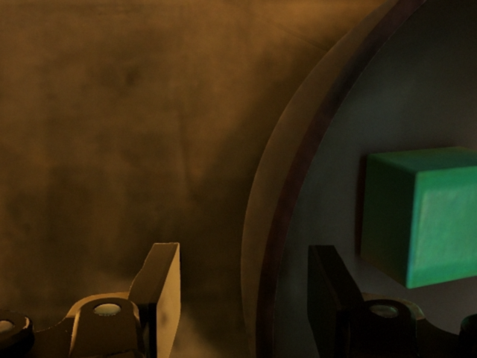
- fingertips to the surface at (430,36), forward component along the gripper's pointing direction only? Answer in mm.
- 30 millimetres
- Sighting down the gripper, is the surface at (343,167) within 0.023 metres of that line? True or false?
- False
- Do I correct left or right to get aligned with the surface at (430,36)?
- Right
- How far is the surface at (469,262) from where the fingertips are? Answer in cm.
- 7.4 centimetres
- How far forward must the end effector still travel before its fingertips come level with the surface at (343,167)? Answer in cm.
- 3.3 centimetres
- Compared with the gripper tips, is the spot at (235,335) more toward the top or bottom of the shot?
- Bottom
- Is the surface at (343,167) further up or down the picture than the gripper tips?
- Up
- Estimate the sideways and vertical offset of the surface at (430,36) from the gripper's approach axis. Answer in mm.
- Right: 57 millimetres; up: 65 millimetres
